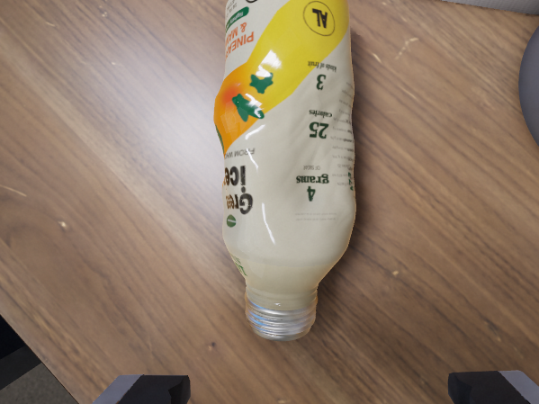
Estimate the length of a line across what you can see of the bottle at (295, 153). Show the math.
Real size ≈ 6.4 cm
Opposite edges: (223, 155), (354, 153)
Size in pixels = √((354 − 223)² + (155 − 153)²) = 131 px
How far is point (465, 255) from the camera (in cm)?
21.0
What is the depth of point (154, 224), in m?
0.216
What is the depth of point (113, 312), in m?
0.212
